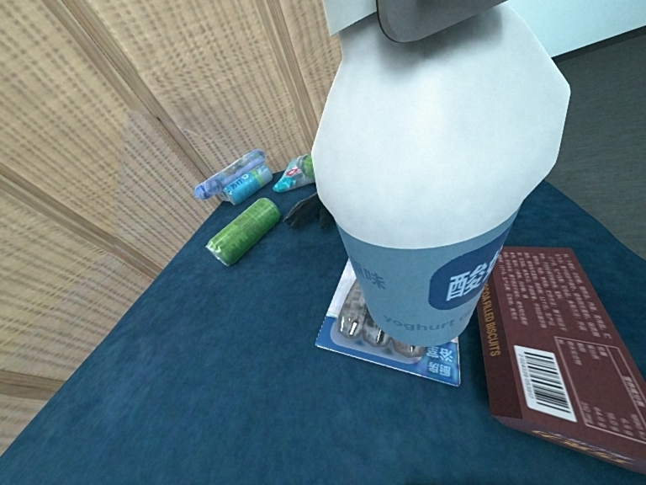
Are the camera and the green can @ (x=245, y=226) less than 90cm apart? Write 1 for yes and 0 for no.
1
The blue can @ (x=235, y=191) is how far from the camera, in centimeters? A rough figure will do. Answer in a sentence.
It's 54cm away.
As seen in the photo, which lies farther from the camera: the spot at pixel (x=237, y=175) or the bottle @ (x=429, y=120)? Tell me briefly.
Looks like the spot at pixel (x=237, y=175).
Is the spot at pixel (x=479, y=61) more remote from the camera than the light purple wipes packet @ (x=210, y=188)? Write 1 for yes and 0 for no.
0
